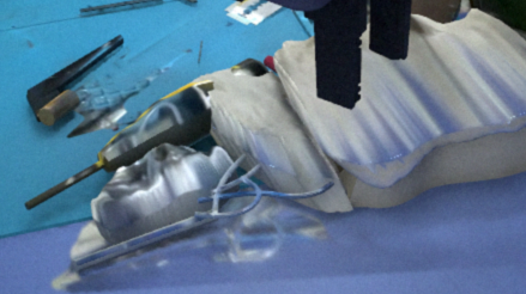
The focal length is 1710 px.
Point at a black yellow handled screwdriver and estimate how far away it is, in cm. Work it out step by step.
Location: (167, 122)
Opposite edges: (25, 205), (209, 103)
Size in the image = √((209 − 25)² + (205 − 103)²) = 210 px
Real size ≈ 9.3 cm
Distance from the camera = focal length × real size ÷ size in the image = 1710 × 9.3 ÷ 210 = 75.7 cm
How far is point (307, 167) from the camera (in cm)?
74.0
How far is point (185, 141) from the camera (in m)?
0.758
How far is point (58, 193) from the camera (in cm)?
73.2
